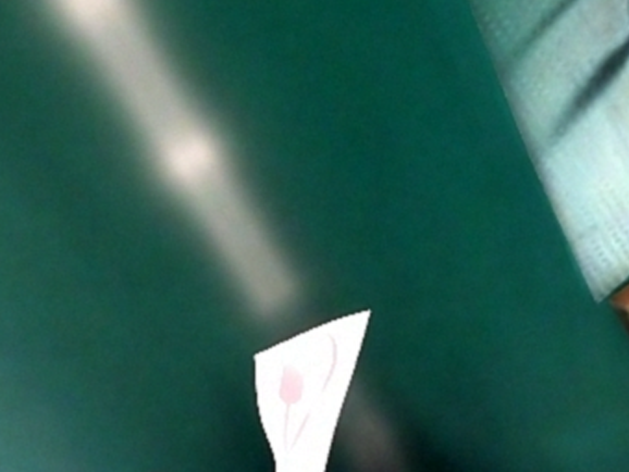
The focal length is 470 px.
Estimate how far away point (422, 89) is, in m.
0.177
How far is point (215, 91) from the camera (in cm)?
17.1
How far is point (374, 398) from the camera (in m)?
0.212
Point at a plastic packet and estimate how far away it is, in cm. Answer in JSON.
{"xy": [291, 391], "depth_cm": 19.6}
